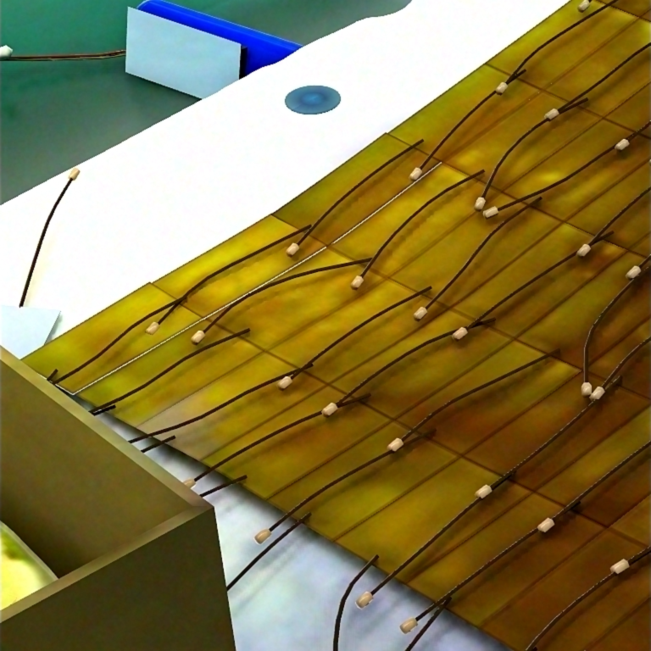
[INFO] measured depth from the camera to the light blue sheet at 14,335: 68.7 cm
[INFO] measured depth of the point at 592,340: 66.9 cm
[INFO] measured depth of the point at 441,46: 80.6 cm
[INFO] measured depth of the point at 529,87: 76.1 cm
